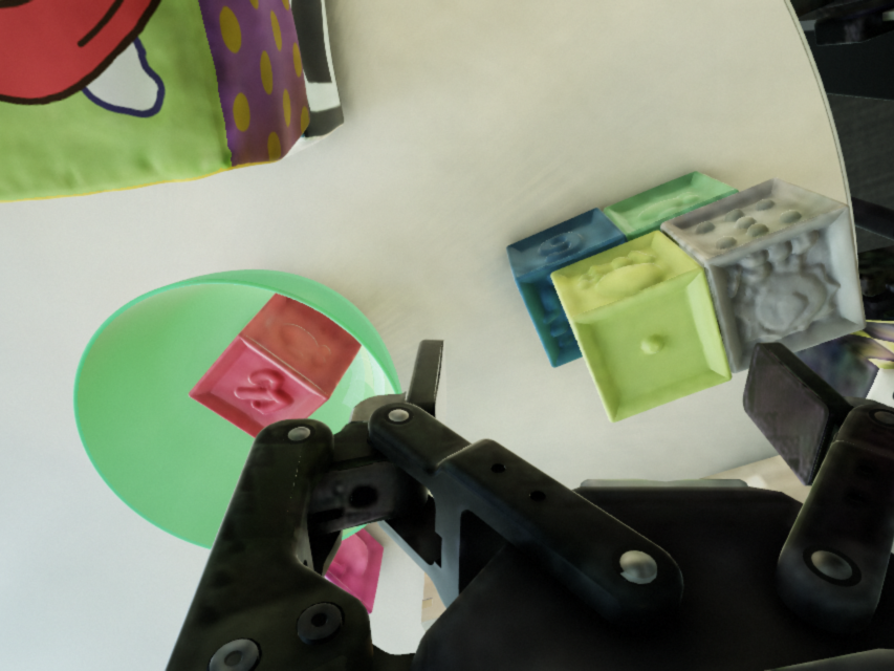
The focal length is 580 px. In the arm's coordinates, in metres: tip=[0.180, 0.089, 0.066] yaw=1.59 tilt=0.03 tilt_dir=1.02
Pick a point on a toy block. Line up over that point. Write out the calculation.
Toy block: at (670, 343)
Where the gripper would land: (534, 223)
Offset right in the image ≈ 0.045 m
Offset up in the image ≈ -0.023 m
Image right, in the arm's axes = (cos(yaw), sin(yaw)) = (cos(1.59), sin(1.59)) = (-0.019, 1.000)
Image up, in the arm's axes = (-sin(yaw), cos(yaw)) = (-1.000, -0.019)
Move = offset right × image right + offset up × image up = 0.045 × (-0.019, 1.000) + (-0.023) × (-1.000, -0.019) = (0.022, 0.045) m
Goal = tip + move = (0.180, 0.089) + (0.022, 0.045) = (0.202, 0.134) m
Length of the move = √(0.022² + 0.045²) = 0.050 m
Lined up already (within 0.02 m)? 0.050 ≥ 0.02, so no
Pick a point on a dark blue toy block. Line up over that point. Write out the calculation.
Dark blue toy block: at (587, 226)
Where the gripper would land: (534, 223)
Offset right in the image ≈ 0.026 m
Offset up in the image ≈ 0.002 m
Image right, in the arm's axes = (cos(yaw), sin(yaw)) = (cos(1.59), sin(1.59)) = (-0.019, 1.000)
Image up, in the arm's axes = (-sin(yaw), cos(yaw)) = (-1.000, -0.019)
Move = offset right × image right + offset up × image up = 0.026 × (-0.019, 1.000) + 0.002 × (-1.000, -0.019) = (-0.002, 0.026) m
Goal = tip + move = (0.180, 0.089) + (-0.002, 0.026) = (0.178, 0.115) m
Length of the move = √((-0.002)² + 0.026²) = 0.026 m
Lined up already (within 0.02 m)? 0.026 ≥ 0.02, so no
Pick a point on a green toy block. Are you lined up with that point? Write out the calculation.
Green toy block: at (692, 188)
Where the gripper would land: (534, 223)
Offset right in the image ≈ 0.079 m
Offset up in the image ≈ 0.021 m
Image right, in the arm's axes = (cos(yaw), sin(yaw)) = (cos(1.59), sin(1.59)) = (-0.019, 1.000)
Image up, in the arm's axes = (-sin(yaw), cos(yaw)) = (-1.000, -0.019)
Move = offset right × image right + offset up × image up = 0.079 × (-0.019, 1.000) + 0.021 × (-1.000, -0.019) = (-0.023, 0.079) m
Goal = tip + move = (0.180, 0.089) + (-0.023, 0.079) = (0.157, 0.168) m
Length of the move = √((-0.023)² + 0.079²) = 0.082 m
Lined up (within 0.02 m)? 0.082 ≥ 0.02, so no
